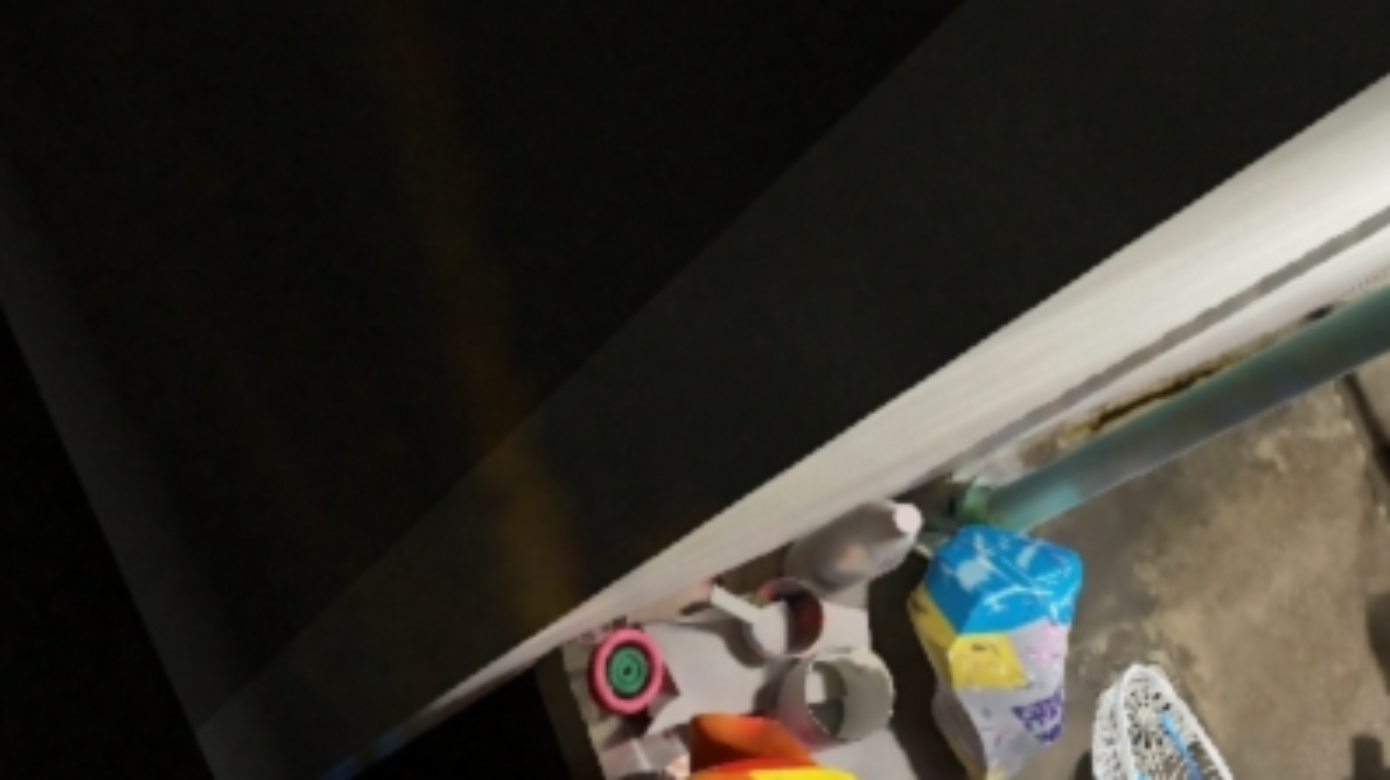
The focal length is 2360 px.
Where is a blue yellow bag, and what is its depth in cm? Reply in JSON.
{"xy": [989, 648], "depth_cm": 198.7}
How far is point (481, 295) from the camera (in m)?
1.514
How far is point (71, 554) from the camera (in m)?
2.693
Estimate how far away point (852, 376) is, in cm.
115.7
